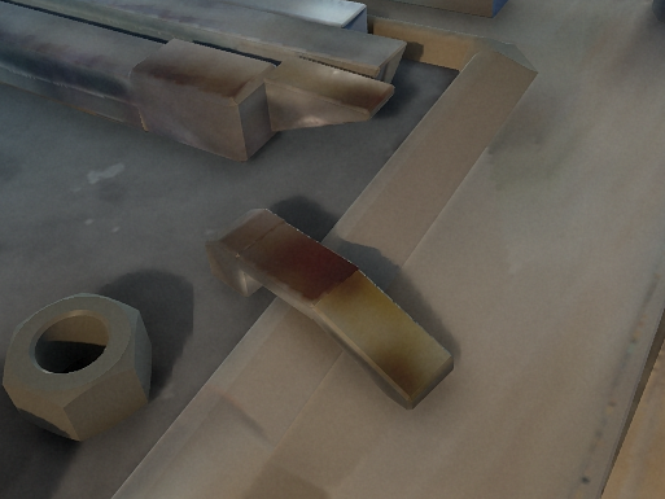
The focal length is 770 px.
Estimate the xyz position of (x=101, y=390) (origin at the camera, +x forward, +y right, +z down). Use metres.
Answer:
(0.122, -0.037, 0.023)

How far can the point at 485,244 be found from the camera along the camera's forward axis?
156 millimetres

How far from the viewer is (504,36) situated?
21.4 centimetres

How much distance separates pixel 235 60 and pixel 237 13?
0.027m

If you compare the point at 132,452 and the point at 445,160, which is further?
the point at 445,160

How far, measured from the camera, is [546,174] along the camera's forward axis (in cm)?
17.1

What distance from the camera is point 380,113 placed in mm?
192

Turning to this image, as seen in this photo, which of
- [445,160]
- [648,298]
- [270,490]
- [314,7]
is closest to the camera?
[270,490]

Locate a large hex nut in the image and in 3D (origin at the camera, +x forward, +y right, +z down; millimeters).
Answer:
[128,363], at (124, -33, 19)

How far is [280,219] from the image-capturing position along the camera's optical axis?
0.146m

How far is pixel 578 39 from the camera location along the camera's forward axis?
0.690 ft

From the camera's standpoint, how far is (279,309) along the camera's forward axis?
139 mm

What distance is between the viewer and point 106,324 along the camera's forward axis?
5.10 inches

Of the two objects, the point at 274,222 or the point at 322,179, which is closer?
the point at 274,222

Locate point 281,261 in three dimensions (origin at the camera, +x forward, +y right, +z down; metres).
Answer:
(0.139, -0.009, 0.002)

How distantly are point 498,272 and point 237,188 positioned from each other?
61 millimetres

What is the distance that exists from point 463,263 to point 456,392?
0.101ft

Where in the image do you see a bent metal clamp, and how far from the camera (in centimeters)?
(397,359), 12.8 centimeters

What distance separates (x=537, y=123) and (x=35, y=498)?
0.134 m
